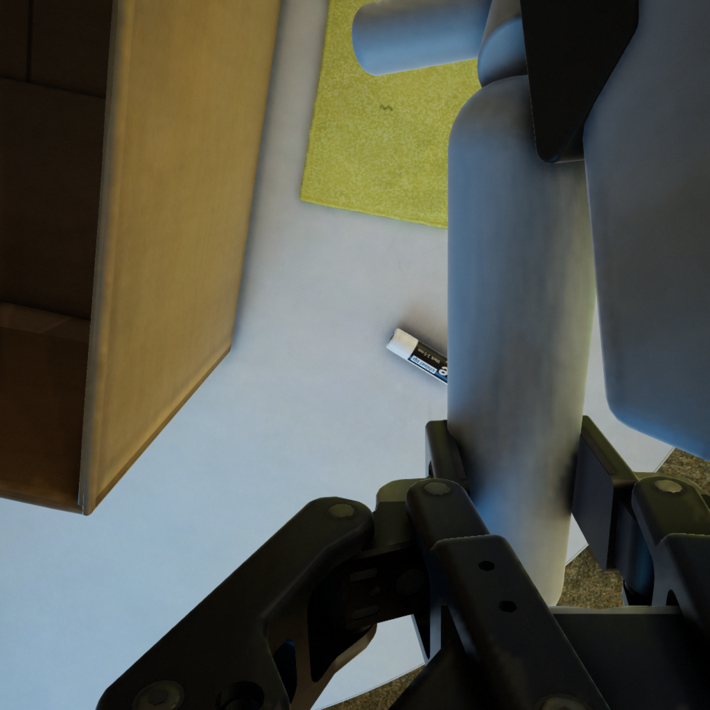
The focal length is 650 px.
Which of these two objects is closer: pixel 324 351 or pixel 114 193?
pixel 114 193

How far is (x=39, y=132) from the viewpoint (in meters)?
0.496

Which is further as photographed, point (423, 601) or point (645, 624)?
point (423, 601)

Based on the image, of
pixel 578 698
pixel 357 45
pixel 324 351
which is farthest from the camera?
pixel 324 351

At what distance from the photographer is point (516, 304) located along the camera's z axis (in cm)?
13.2

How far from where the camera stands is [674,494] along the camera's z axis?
119 millimetres

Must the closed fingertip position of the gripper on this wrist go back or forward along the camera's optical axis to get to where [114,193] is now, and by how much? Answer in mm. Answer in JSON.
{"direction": "forward", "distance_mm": 78}

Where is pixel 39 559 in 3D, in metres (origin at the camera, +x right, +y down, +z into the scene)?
(-0.301, 0.195, 0.620)

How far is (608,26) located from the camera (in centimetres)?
9.8

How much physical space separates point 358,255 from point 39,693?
558 millimetres

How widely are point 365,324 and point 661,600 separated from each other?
431mm

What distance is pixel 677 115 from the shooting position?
94 millimetres

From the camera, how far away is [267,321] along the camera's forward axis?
53.3cm

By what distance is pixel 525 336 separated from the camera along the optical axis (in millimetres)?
134

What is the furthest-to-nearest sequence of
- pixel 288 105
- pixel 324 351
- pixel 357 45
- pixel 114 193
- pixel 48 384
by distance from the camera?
pixel 324 351 → pixel 288 105 → pixel 48 384 → pixel 114 193 → pixel 357 45

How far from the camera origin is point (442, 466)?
0.141 metres

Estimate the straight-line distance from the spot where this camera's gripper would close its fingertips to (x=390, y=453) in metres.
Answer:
0.391

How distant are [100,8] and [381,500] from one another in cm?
47.9

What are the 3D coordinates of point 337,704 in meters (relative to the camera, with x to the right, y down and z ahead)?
(-0.042, 0.827, 1.537)

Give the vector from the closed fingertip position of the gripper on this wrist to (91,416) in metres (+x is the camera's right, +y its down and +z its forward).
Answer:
(-0.150, 0.001, 0.104)

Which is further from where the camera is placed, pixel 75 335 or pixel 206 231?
pixel 75 335

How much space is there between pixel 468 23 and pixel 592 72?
0.159 ft

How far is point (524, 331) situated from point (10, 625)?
27.24 inches

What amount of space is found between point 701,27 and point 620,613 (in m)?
0.083

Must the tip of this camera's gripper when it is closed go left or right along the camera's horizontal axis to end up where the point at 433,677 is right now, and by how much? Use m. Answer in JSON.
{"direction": "left", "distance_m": 0.029}

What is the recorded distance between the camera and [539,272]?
0.129m

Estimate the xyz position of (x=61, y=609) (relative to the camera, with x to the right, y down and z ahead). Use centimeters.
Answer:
(-28.7, 24.9, 63.5)
